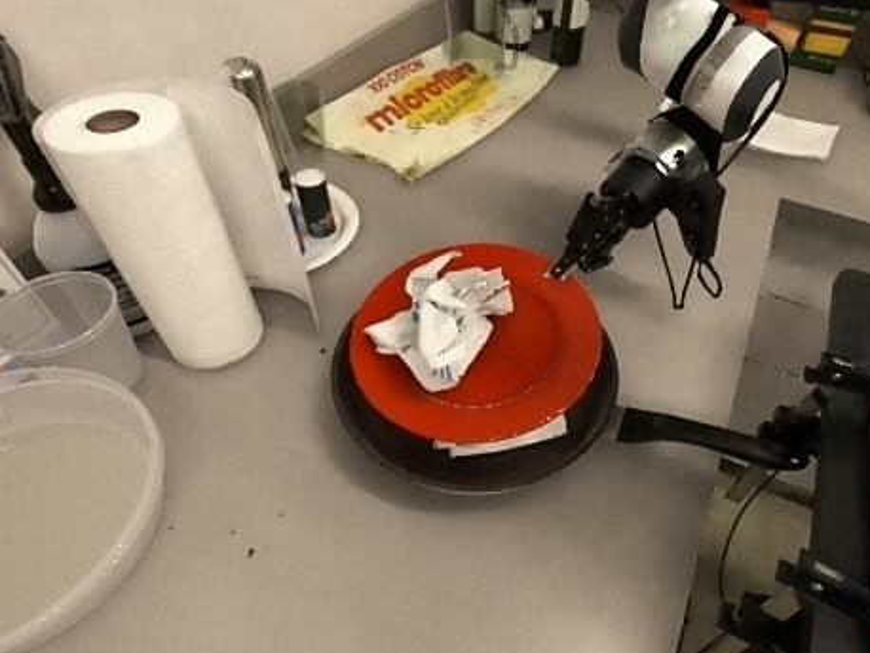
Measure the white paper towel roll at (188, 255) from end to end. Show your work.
Real size ≈ 30.2 cm
Edge pixels: (130, 80), (225, 364)
Size in pixels = sqrt((225 - 130)^2 + (364 - 80)^2) = 299 px
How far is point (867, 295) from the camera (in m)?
0.622
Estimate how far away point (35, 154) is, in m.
0.545
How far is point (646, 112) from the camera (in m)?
1.143
